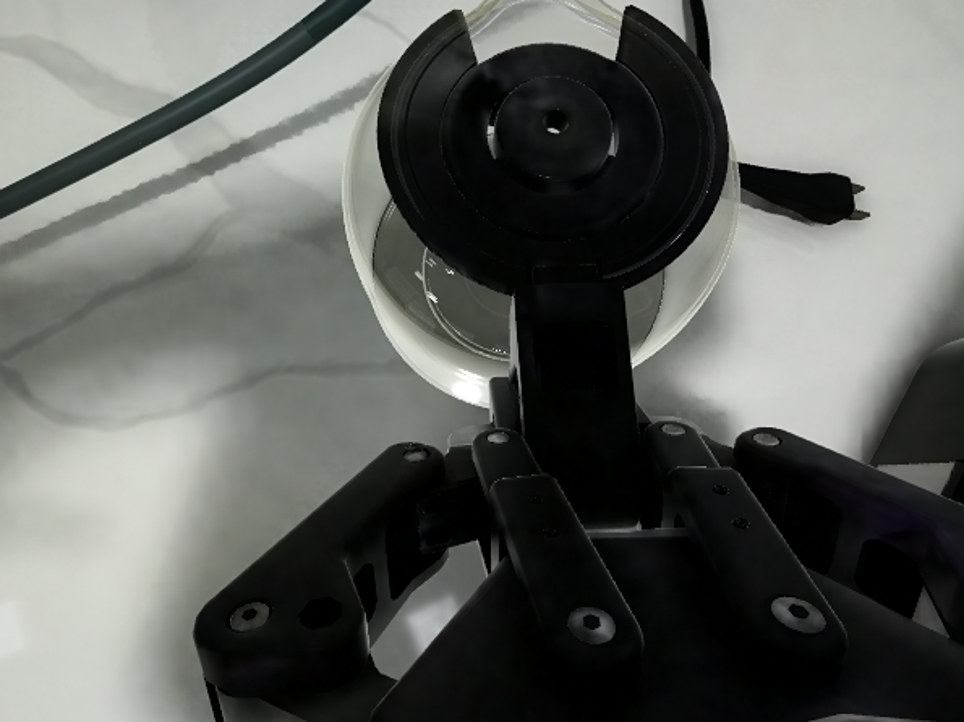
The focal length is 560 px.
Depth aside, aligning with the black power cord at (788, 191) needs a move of 11cm right and 6cm up.
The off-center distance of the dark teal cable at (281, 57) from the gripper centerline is 9cm left.
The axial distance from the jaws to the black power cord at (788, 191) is 8cm.
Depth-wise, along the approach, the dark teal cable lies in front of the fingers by 6cm.
